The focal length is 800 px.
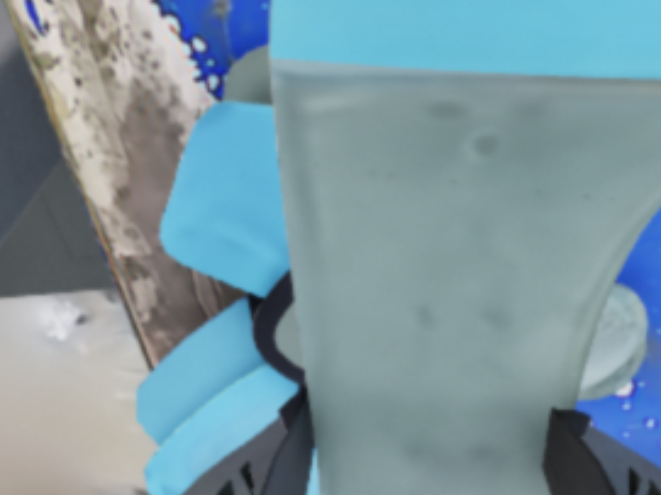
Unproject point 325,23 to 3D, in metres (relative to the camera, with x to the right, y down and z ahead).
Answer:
(0.000, -0.029, 0.105)

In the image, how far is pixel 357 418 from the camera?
0.149 meters

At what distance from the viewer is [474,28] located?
10.3 centimetres

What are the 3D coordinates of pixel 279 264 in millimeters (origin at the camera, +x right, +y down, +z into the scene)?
(-20, 8, 345)

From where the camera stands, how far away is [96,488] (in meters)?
1.587

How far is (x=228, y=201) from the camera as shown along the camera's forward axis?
31.9 centimetres

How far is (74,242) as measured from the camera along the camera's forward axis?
1.165 meters

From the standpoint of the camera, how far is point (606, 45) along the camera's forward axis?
0.105m

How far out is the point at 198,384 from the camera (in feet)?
1.241

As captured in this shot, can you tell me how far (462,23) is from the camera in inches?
4.05

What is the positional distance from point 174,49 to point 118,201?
0.271ft

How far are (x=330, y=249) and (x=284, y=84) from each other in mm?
30
